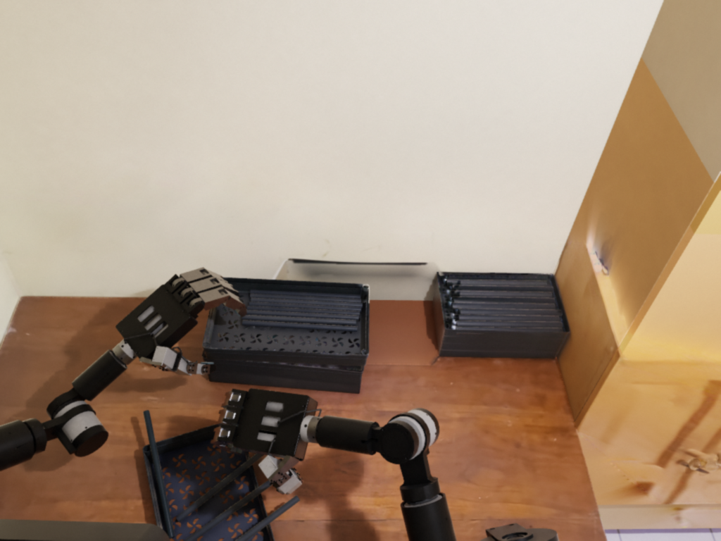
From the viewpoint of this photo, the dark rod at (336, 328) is 1.50 m away.
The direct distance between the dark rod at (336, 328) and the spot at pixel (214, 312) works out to 0.27 m.
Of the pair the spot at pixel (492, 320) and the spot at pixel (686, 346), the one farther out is the spot at pixel (492, 320).
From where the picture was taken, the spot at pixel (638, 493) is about 1.76 m away.
